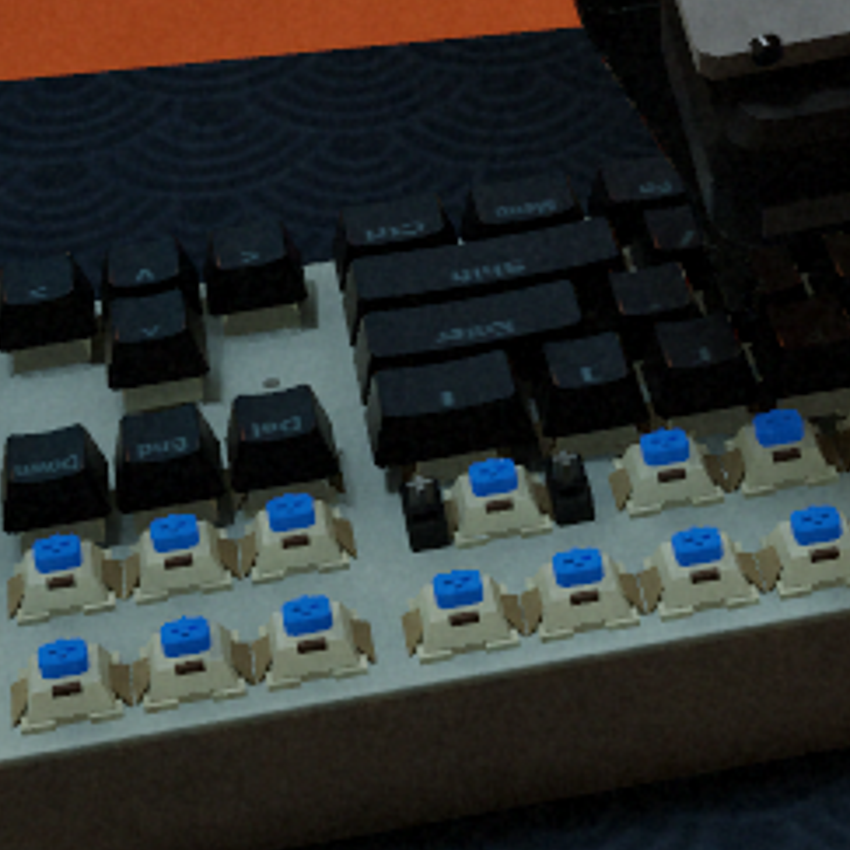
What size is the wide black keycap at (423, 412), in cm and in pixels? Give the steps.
Physical span ≈ 2.8 cm
Edges: (366, 423), (527, 394)
Apparent span = √((527 − 366)² + (423 − 394)²) = 164 px
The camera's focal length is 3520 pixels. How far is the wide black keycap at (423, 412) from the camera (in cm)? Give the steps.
Depth = focal length × physical span ÷ apparent span = 3520 × 2.8 ÷ 164 = 60.1 cm
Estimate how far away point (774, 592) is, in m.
0.549
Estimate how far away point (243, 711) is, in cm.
53.7
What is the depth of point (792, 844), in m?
0.555
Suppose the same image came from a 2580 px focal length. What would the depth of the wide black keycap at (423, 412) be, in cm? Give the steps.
Depth = focal length × physical span ÷ apparent span = 2580 × 2.8 ÷ 164 = 44.0 cm
